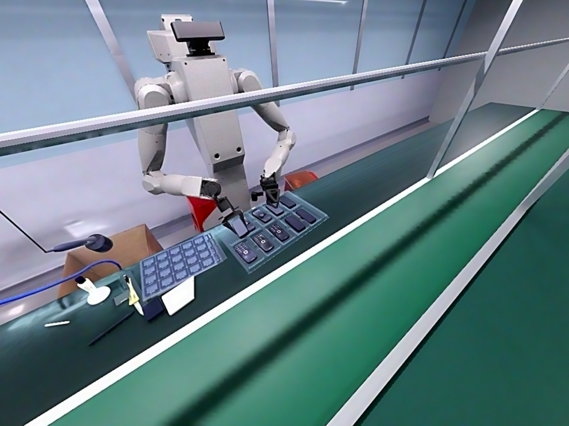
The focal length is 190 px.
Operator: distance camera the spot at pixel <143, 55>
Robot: Around 52.3 in.
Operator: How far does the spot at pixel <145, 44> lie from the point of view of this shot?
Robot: Around 51.4 in.
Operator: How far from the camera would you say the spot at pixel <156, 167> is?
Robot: Around 39.8 in.
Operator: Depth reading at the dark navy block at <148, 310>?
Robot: Around 26.9 in.
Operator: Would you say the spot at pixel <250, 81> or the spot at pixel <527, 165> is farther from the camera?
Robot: The spot at pixel <527, 165>.
